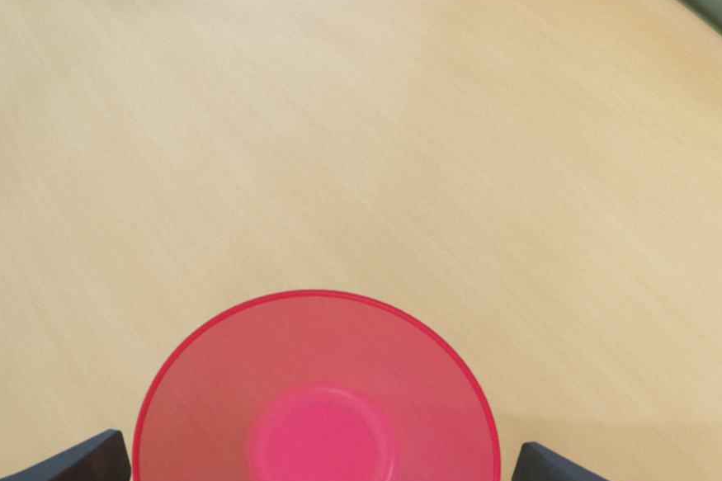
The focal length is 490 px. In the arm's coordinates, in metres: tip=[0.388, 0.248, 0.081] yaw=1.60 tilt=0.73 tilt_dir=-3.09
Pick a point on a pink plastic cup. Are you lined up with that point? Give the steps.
Pink plastic cup: at (343, 434)
Going straight down, the gripper lands at: (324, 458)
Error right in the picture ~ 0.007 m
Error up in the picture ~ 0.009 m
Picture right, in the arm's axes = (cos(yaw), sin(yaw)) = (cos(1.60), sin(1.60)) = (-0.029, 1.000)
Picture up, in the arm's axes = (-sin(yaw), cos(yaw)) = (-1.000, -0.029)
Move = error right * picture right + error up * picture up = 0.007 * (-0.029, 1.000) + 0.009 * (-1.000, -0.029) = (-0.009, 0.007) m
Goal = tip + move = (0.388, 0.248) + (-0.009, 0.007) = (0.379, 0.255) m
Distance to move = sqrt((-0.009)**2 + 0.007**2) = 0.011 m
Lined up (within 0.02 m)? 0.011 < 0.02, so yes
